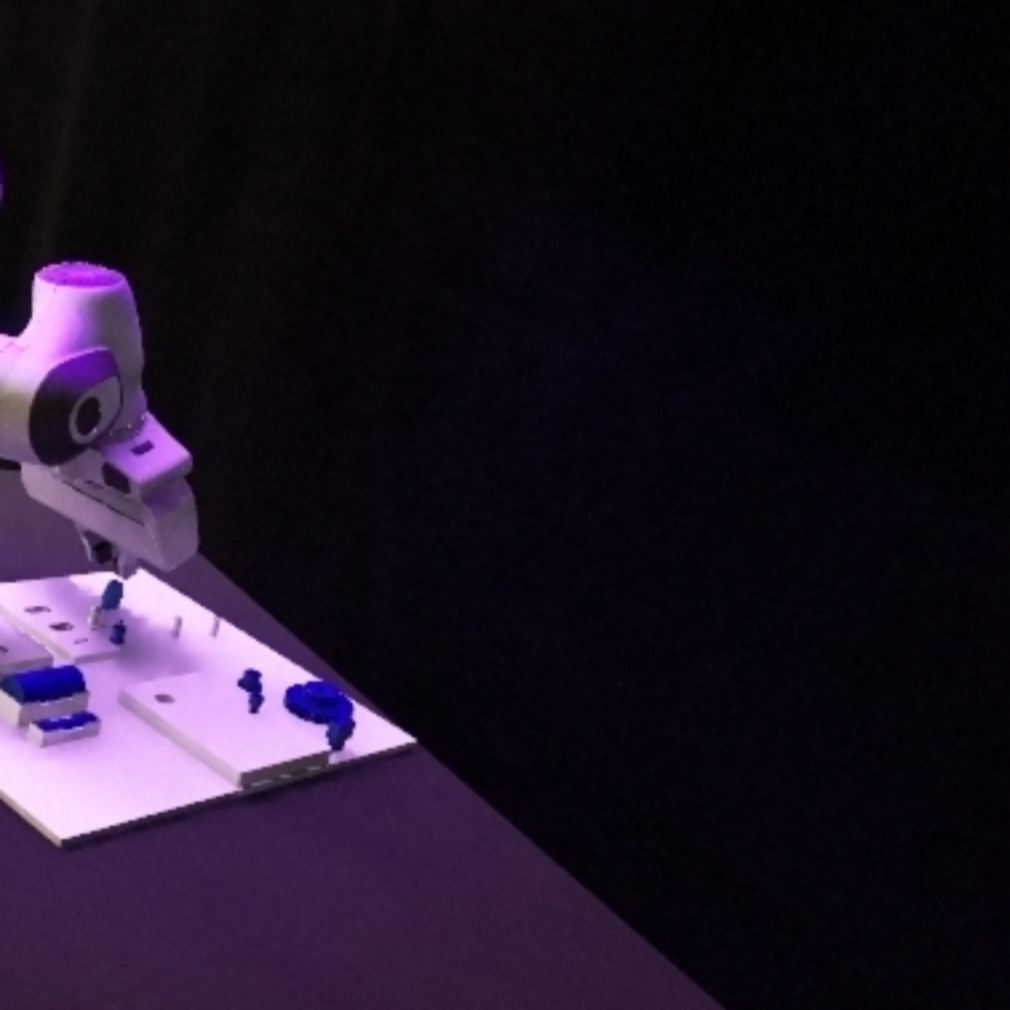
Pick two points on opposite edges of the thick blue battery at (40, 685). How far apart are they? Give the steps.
Real size ~ 6.2 cm
Edges: (7, 691), (84, 678)
Size in the image = sqrt((84 - 7)**2 + (691 - 678)**2) = 78 px
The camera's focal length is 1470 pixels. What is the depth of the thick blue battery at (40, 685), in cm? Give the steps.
Depth = focal length * real size / size in the image = 1470 * 6.2 / 78 = 116.8 cm
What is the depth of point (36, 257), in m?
2.863
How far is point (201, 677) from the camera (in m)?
1.264
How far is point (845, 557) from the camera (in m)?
1.390
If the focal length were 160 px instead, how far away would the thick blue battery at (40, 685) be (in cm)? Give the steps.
Depth = focal length * real size / size in the image = 160 * 6.2 / 78 = 12.7 cm
